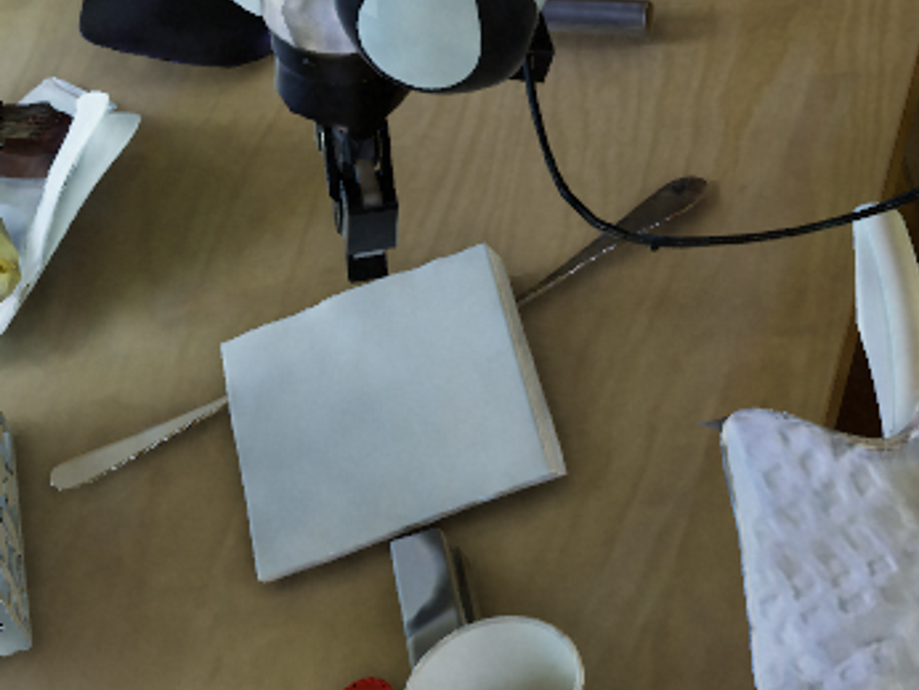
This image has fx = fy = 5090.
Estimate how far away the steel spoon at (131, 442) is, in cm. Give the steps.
Actual size ≈ 10.6 cm
Edges: (53, 482), (228, 395)
Size in the image = √((228 − 53)² + (482 − 395)²) = 195 px
Distance from the camera = focal length × actual size / size in the image = 5090 × 10.6 / 195 = 276.7 cm
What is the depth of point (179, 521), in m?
2.726
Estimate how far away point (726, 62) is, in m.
2.860
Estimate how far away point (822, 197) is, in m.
2.771
